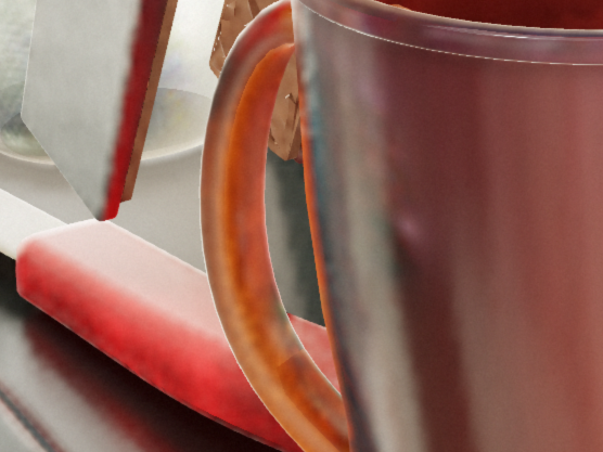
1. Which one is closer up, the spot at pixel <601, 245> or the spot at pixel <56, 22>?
The spot at pixel <601, 245> is nearer.
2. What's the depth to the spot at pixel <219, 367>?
It's 0.471 m away.
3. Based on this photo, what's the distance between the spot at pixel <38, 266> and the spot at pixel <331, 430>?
Around 0.131 m.
